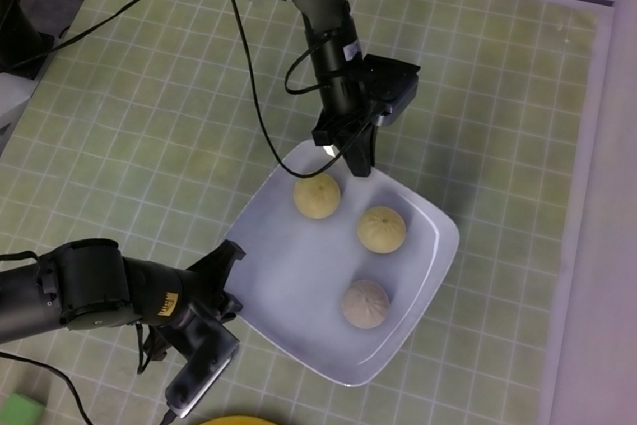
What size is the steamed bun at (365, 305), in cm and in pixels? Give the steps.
Actual span ≈ 5.1 cm
Edge pixels: (362, 280), (368, 327)
Span in pixels = √((368 - 362)² + (327 - 280)²) = 47 px
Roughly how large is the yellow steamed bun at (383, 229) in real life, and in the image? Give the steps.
Actual span ≈ 5.4 cm
Edge pixels: (357, 229), (405, 229)
Span in pixels = 405 - 357 = 48 px
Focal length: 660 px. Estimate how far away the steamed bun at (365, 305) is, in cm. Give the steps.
Depth = focal length · actual span / span in pixels = 660 · 5.1 / 47 = 71.6 cm
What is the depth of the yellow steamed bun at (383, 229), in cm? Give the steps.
Depth = focal length · actual span / span in pixels = 660 · 5.4 / 48 = 74.3 cm
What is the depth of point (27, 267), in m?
0.54
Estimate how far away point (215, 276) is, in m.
0.67
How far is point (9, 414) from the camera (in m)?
0.78
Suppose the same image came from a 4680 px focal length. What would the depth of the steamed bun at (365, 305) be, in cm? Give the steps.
Depth = focal length · actual span / span in pixels = 4680 · 5.1 / 47 = 507.8 cm
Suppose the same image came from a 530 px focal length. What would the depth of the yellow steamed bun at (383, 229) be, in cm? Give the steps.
Depth = focal length · actual span / span in pixels = 530 · 5.4 / 48 = 59.6 cm
